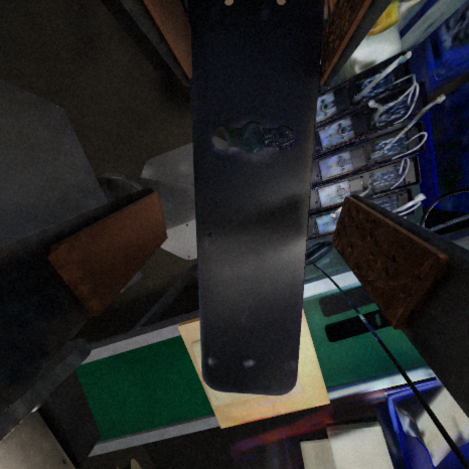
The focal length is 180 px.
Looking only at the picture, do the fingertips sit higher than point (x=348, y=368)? yes
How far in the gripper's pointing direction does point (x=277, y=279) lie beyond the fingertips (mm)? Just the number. 12
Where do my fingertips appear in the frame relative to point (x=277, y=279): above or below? above
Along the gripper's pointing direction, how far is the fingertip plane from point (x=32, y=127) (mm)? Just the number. 148
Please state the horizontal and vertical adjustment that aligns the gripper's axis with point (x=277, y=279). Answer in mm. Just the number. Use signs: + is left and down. -18, 49
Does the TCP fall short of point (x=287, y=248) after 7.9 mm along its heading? yes
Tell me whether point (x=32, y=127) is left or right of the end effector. left
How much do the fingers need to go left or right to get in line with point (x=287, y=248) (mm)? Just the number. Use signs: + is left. -24
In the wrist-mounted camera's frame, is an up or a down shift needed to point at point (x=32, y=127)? up
